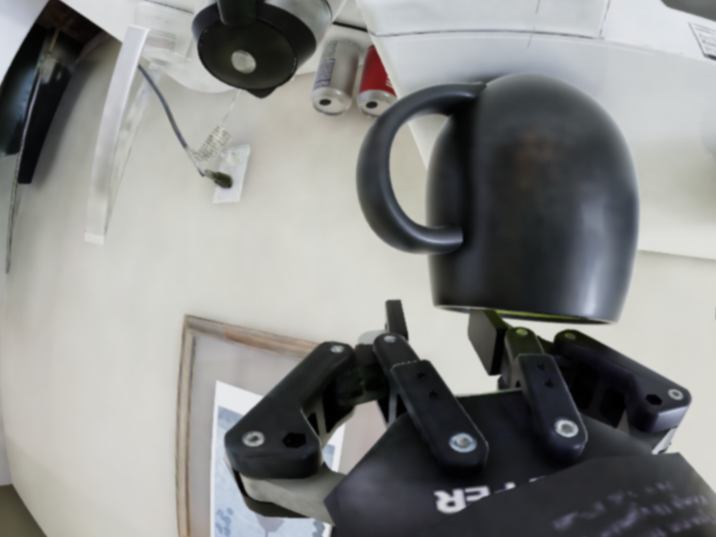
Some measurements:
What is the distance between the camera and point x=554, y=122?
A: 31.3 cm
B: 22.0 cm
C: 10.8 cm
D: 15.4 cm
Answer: C: 10.8 cm
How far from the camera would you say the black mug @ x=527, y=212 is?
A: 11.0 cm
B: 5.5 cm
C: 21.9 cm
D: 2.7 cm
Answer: A: 11.0 cm
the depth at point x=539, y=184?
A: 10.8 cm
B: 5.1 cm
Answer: A: 10.8 cm
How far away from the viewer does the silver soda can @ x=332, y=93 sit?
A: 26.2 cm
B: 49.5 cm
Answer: B: 49.5 cm
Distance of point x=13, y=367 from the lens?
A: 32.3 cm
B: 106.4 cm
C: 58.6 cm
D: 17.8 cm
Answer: B: 106.4 cm
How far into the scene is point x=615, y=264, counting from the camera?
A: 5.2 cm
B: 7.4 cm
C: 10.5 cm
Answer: C: 10.5 cm
